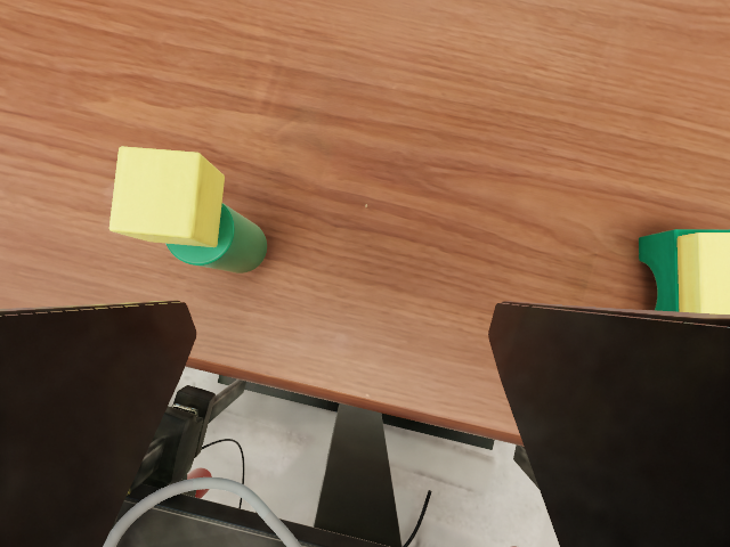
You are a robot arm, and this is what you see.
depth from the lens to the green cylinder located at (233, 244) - 0.182 metres
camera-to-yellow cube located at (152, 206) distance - 0.151 metres
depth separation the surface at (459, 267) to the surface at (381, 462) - 0.318 metres
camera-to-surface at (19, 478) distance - 0.057 metres
